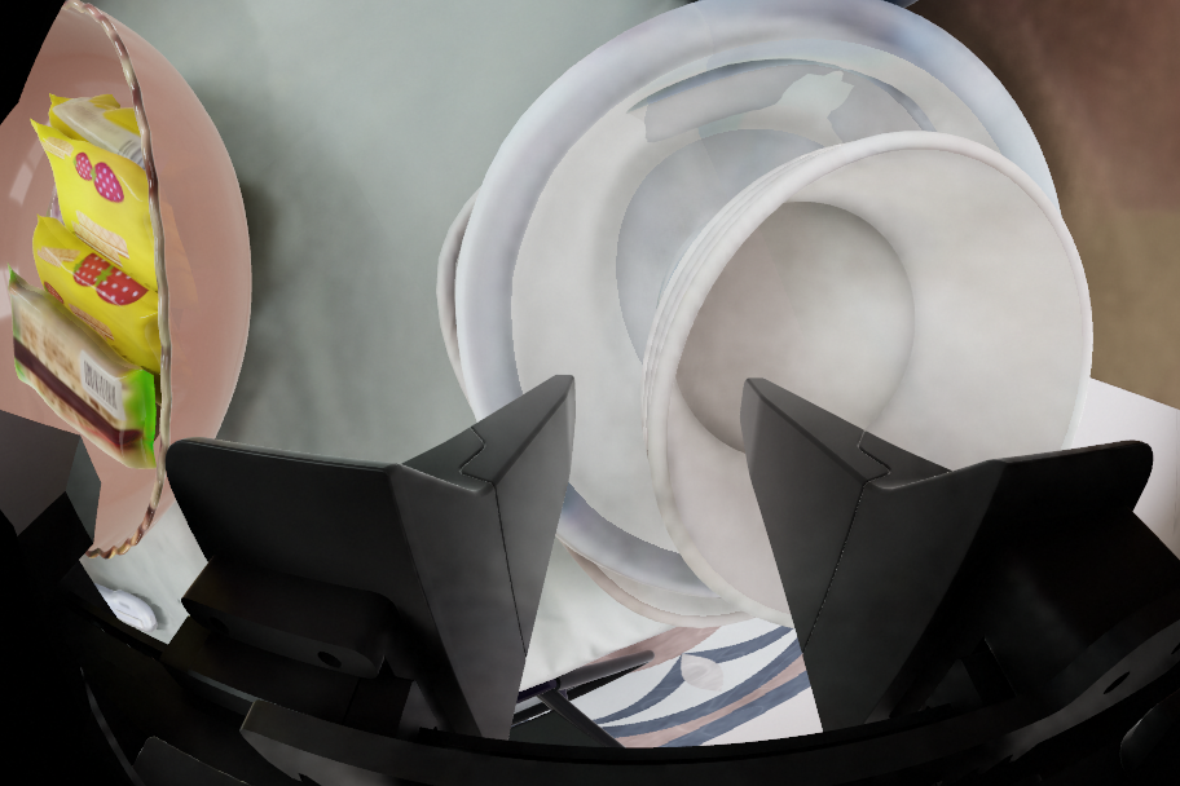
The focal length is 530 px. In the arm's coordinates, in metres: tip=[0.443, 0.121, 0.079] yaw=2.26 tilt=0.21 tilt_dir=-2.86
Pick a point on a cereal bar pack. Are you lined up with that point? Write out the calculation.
Cereal bar pack: at (40, 339)
Where the gripper would land: (653, 388)
Offset right in the image ≈ -0.265 m
Offset up in the image ≈ 0.004 m
Image right, in the arm's axes = (cos(yaw), sin(yaw)) = (cos(2.26), sin(2.26)) = (-0.636, 0.772)
Image up, in the arm's axes = (-sin(yaw), cos(yaw)) = (-0.772, -0.636)
Move = offset right * image right + offset up * image up = -0.265 * (-0.636, 0.772) + 0.004 * (-0.772, -0.636) = (0.165, -0.207) m
Target = tip + move = (0.443, 0.121) + (0.165, -0.207) = (0.608, -0.086) m
Distance to move = sqrt(0.165^2 + (-0.207)^2) = 0.265 m
Lined up (within 0.02 m)? 0.265 >= 0.02, so no
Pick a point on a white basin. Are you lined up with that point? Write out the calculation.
White basin: at (754, 89)
Where the gripper would land: (653, 388)
Offset right in the image ≈ 0.037 m
Offset up in the image ≈ 0.084 m
Image right, in the arm's axes = (cos(yaw), sin(yaw)) = (cos(2.26), sin(2.26)) = (-0.636, 0.772)
Image up, in the arm's axes = (-sin(yaw), cos(yaw)) = (-0.772, -0.636)
Move = offset right * image right + offset up * image up = 0.037 * (-0.636, 0.772) + 0.084 * (-0.772, -0.636) = (-0.088, -0.025) m
Target = tip + move = (0.443, 0.121) + (-0.088, -0.025) = (0.355, 0.096) m
Distance to move = sqrt((-0.088)^2 + (-0.025)^2) = 0.091 m
Lined up (within 0.02 m)? 0.091 >= 0.02, so no
